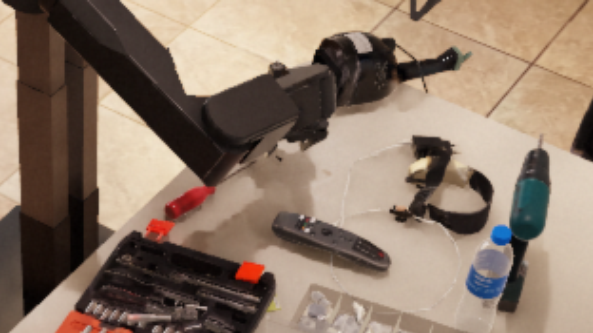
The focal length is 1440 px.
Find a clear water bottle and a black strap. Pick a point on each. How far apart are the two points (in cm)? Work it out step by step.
Clear water bottle: pixel (479, 322), depth ≈ 215.6 cm
Black strap: pixel (426, 168), depth ≈ 240.6 cm
Gap across the image ≈ 25.6 cm
Depth gap = 240.6 - 215.6 = 25.0 cm
Distance = √(gap across the image² + depth gap²) = √(25.6² + 25.0²) = 35.8 cm
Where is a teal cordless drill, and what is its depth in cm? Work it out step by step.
Pixel: (531, 204)
Edge pixels: (509, 215), (547, 220)
Size in pixels = √((547 - 509)² + (220 - 215)²) = 38 px
Real size ≈ 5.3 cm
Depth = focal length × real size / size in pixels = 1440 × 5.3 / 38 = 200.8 cm
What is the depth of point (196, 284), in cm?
221.7
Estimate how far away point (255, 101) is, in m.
2.056
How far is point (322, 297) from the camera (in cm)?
218.3
